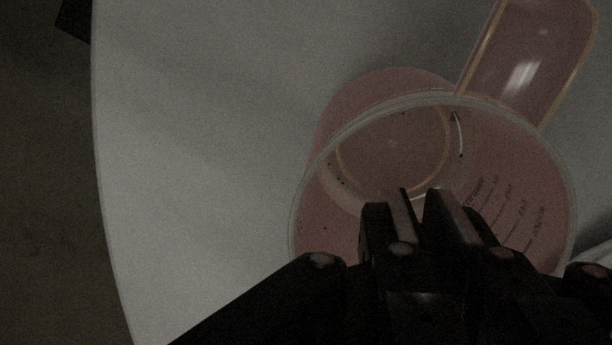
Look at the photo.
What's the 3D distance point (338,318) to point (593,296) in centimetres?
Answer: 5.2
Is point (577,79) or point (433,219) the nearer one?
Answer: point (433,219)
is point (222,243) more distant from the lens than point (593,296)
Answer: yes
